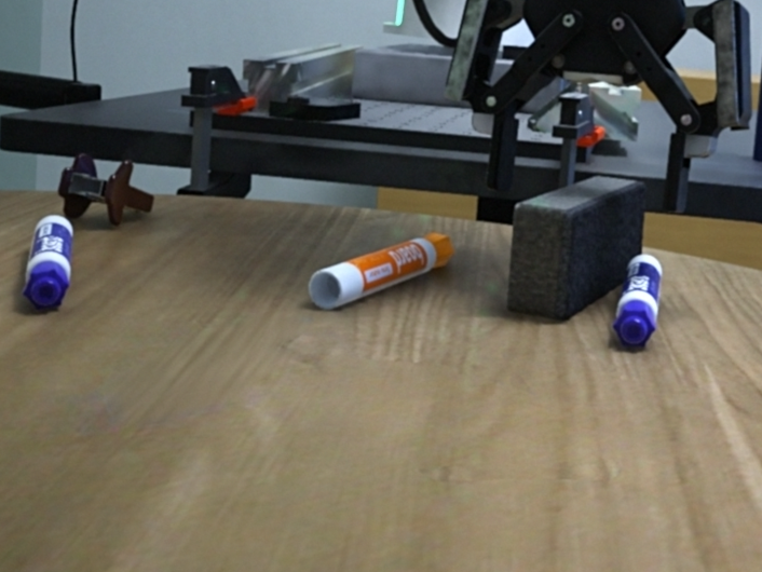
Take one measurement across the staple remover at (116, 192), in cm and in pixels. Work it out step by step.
True span ≈ 5.6 cm
Opposite edges: (59, 182), (154, 199)
Span in the image = √((154 − 59)² + (199 − 182)²) = 97 px
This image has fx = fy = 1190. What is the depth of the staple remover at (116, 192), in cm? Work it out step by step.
Depth = focal length × true span ÷ span in the image = 1190 × 5.6 ÷ 97 = 68.7 cm
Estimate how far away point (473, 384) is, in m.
0.437
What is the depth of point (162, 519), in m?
0.308
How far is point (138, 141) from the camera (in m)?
0.859
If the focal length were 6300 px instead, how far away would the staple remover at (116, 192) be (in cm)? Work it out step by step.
Depth = focal length × true span ÷ span in the image = 6300 × 5.6 ÷ 97 = 363.7 cm
